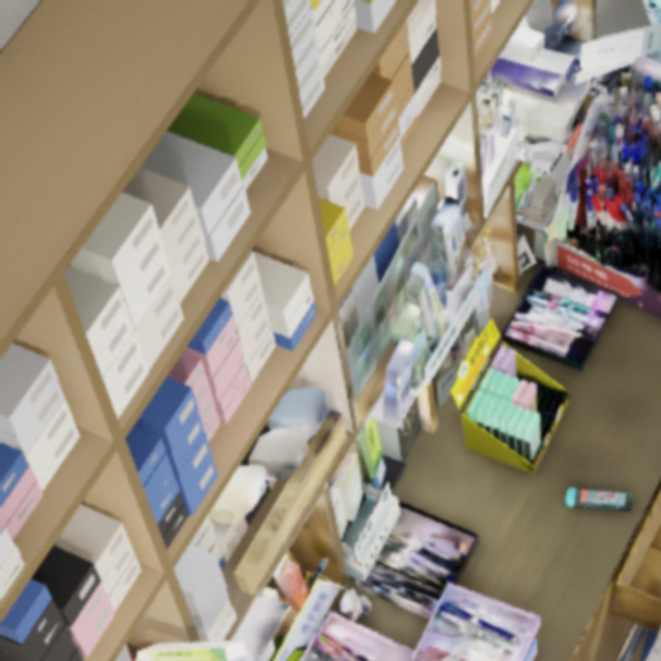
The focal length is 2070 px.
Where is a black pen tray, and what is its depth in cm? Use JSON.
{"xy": [541, 338], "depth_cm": 374.7}
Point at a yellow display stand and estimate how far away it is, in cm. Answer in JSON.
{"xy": [477, 438], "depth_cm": 359.3}
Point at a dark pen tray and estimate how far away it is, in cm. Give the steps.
Location: (397, 543)
Opposite edges: (391, 533), (466, 565)
Size in pixels = sqrt((466 - 391)^2 + (565 - 533)^2) = 82 px
True size ≈ 14.5 cm
Depth = focal length * true size / size in pixels = 2070 * 14.5 / 82 = 366.0 cm
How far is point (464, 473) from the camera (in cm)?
361.9
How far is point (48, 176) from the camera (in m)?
2.240
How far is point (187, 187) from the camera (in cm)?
246.4
